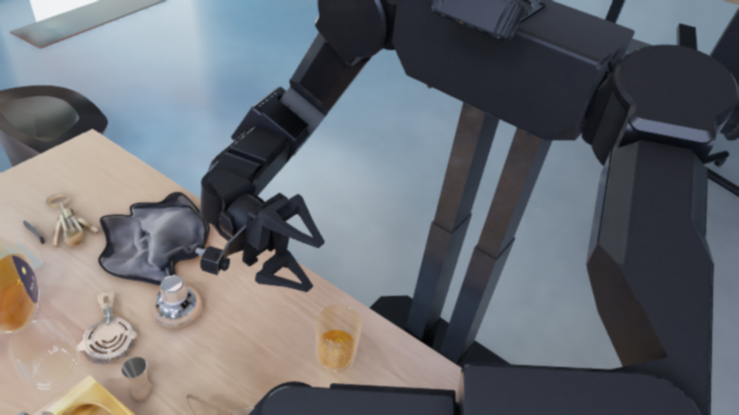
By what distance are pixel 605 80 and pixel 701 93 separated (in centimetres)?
9.4

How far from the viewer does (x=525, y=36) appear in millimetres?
616

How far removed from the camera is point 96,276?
3.549 feet

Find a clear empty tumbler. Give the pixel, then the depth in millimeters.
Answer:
(47, 368), 860 millimeters

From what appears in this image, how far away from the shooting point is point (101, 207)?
3.985ft

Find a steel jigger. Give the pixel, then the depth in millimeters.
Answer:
(141,386), 893 millimeters

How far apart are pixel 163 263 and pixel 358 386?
2.501ft

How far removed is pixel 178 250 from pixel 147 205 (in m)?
0.165

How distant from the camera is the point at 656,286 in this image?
465 millimetres

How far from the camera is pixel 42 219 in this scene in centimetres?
117.4

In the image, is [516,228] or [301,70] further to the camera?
[516,228]

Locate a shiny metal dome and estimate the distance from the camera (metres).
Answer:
(183, 313), 0.999 metres

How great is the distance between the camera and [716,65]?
585 millimetres

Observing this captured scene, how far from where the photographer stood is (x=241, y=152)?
0.873 metres

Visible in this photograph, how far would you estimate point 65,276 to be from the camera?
1.074 metres

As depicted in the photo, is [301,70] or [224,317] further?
[224,317]

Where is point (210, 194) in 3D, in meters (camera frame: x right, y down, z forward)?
(-0.221, -0.018, 0.777)

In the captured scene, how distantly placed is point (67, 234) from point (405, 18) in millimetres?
811

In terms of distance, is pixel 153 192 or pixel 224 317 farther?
pixel 153 192

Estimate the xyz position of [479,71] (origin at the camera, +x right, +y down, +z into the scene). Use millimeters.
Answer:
(133, -164, 674)

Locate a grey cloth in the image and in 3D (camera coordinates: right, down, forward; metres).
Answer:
(139, 250), at (-0.458, 0.085, 1.111)

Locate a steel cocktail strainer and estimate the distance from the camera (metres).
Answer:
(107, 334), 0.965 metres

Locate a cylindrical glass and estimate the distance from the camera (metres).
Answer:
(330,324), 0.988 metres
